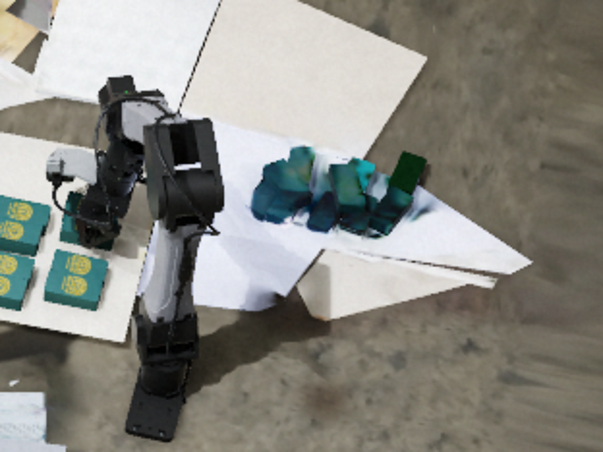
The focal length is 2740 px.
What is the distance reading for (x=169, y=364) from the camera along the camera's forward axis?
12.493 ft

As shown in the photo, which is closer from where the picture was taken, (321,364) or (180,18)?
(321,364)

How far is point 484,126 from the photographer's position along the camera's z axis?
4.30 metres

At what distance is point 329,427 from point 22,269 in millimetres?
496

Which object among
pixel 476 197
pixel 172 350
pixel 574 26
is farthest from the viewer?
pixel 574 26

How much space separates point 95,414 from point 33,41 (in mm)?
735

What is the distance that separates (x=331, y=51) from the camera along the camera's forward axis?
435.6 cm

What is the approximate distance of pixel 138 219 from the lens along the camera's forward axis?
4047 millimetres

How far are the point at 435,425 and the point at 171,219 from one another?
555mm

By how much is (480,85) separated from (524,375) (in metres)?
0.58

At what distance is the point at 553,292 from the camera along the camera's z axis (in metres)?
4.10

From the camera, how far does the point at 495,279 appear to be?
409.5 centimetres

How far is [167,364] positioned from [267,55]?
0.71 meters

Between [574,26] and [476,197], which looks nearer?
[476,197]

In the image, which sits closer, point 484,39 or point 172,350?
point 172,350

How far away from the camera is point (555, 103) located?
171.71 inches

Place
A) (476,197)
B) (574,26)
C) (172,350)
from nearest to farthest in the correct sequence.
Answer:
1. (172,350)
2. (476,197)
3. (574,26)

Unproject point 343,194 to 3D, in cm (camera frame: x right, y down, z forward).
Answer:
(6.2, -4.8, 410.8)

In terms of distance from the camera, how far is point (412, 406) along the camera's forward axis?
12.842 ft

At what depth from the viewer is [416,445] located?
386.9 centimetres

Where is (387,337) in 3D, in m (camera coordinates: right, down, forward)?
(0.125, 0.162, 3.993)

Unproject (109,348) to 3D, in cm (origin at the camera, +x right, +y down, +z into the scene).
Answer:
(-27.5, 17.6, 390.6)

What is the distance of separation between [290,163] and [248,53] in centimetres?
25.1
